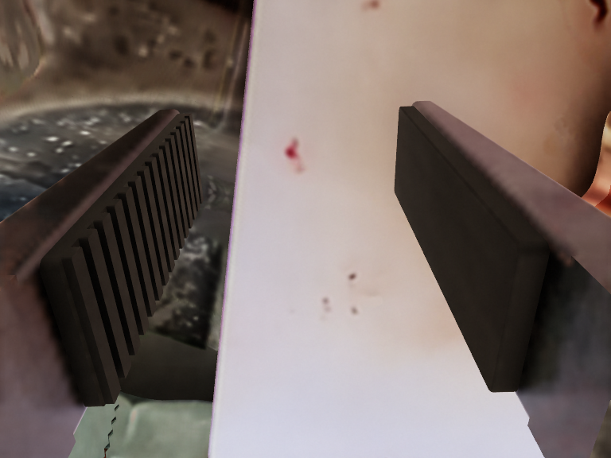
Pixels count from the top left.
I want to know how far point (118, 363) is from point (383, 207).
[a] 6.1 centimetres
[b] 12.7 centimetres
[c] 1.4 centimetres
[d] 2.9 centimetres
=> [b] 12.7 centimetres
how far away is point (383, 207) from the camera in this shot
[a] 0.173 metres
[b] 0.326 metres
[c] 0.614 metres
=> [a] 0.173 metres
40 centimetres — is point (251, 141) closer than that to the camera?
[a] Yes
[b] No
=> [a] Yes
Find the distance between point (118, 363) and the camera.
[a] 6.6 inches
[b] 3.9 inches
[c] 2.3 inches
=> [c] 2.3 inches
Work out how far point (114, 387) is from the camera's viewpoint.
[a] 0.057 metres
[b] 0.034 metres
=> [a] 0.057 metres
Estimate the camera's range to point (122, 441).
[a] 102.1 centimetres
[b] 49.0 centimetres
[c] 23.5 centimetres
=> [c] 23.5 centimetres
